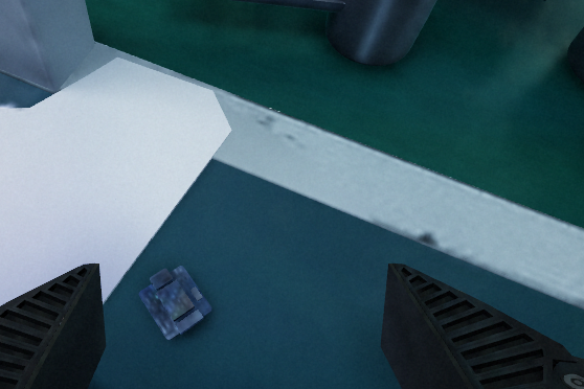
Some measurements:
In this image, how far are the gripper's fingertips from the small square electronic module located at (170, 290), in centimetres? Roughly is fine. The separation between the fingertips and the small square electronic module located at (170, 290) measures 8cm.
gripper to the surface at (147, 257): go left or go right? Relative to the end effector, the surface at (147, 257) falls on the left.
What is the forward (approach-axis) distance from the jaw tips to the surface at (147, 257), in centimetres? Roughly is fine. Looking down the gripper's axis, the fingertips are behind the surface at (147, 257) by 8cm.
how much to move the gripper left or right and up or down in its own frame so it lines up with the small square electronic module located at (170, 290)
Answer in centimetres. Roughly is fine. Aligning the claw with the small square electronic module located at (170, 290) in the tool frame takes 3cm left and 4cm down.
